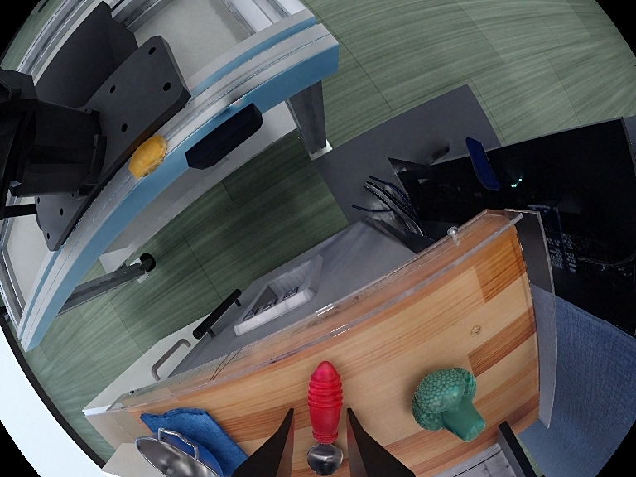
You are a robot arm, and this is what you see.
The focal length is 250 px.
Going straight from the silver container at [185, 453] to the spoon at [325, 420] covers 12.4 centimeters.
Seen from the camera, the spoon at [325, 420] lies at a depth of 13.6 centimeters.
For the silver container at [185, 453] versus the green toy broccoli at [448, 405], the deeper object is the silver container.
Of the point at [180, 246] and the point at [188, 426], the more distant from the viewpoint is the point at [180, 246].
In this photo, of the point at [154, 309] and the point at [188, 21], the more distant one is the point at [154, 309].
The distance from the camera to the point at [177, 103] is 11.7 centimeters.
